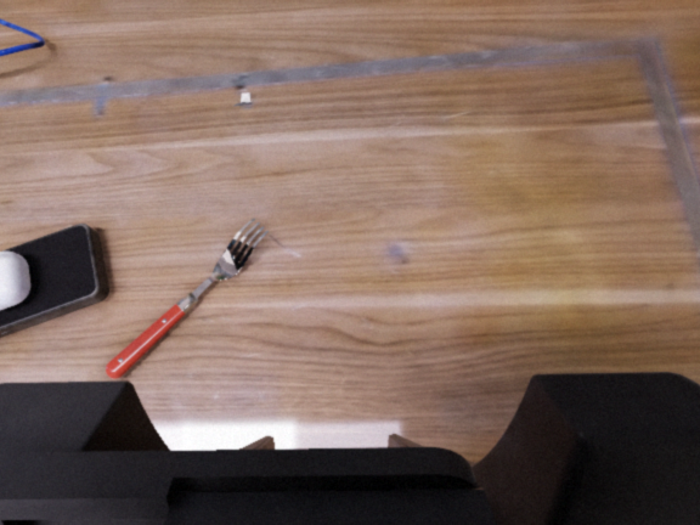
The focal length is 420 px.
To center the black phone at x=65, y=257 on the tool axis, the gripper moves 248 millimetres left and 44 millimetres down.
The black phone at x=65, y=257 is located 354 millimetres from the end effector's fingertips.
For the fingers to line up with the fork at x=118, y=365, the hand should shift 183 millimetres left.
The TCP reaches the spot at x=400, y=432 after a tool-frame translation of 61 millimetres right, 148 millimetres down and 136 millimetres forward.
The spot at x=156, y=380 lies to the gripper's left.
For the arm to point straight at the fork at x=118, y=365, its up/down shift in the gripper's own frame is 116 millimetres down.
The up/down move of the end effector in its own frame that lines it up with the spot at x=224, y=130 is 55 millimetres up.
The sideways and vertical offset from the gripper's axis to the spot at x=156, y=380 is 151 millimetres left and 132 millimetres down.
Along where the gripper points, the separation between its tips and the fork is 180 millimetres.
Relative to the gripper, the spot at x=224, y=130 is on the left.
